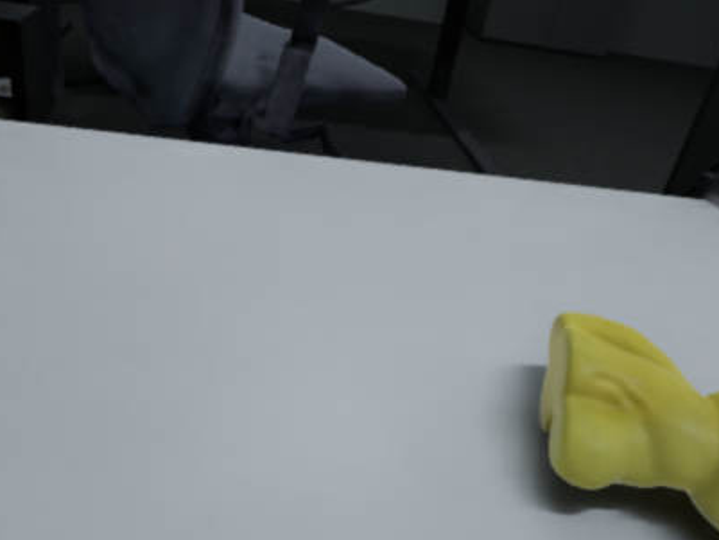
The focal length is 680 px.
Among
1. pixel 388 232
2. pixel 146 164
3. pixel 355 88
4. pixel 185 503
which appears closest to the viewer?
pixel 185 503

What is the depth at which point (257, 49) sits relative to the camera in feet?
4.648

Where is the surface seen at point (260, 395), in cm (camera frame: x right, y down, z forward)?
(-2.9, 3.7, 20.0)

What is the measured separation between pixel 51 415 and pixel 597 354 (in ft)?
0.491

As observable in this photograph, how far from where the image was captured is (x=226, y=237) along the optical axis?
0.921 ft

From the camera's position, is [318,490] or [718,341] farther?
[718,341]

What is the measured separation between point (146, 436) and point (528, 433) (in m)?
0.112

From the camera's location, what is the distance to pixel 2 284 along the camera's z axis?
0.227m

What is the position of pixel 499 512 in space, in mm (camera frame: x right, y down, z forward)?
(37, 64, 175)

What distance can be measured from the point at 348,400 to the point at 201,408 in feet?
0.143

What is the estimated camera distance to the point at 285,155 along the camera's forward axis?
374 millimetres

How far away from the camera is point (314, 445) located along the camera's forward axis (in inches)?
7.30

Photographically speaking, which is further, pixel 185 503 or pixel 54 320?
pixel 54 320

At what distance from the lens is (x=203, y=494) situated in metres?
0.165

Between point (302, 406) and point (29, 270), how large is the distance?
112mm

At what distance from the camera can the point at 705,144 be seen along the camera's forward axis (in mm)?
1351

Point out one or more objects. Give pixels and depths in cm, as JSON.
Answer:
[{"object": "yellow rubber toy", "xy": [646, 438], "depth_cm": 17.4}]

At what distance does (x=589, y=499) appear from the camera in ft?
0.606
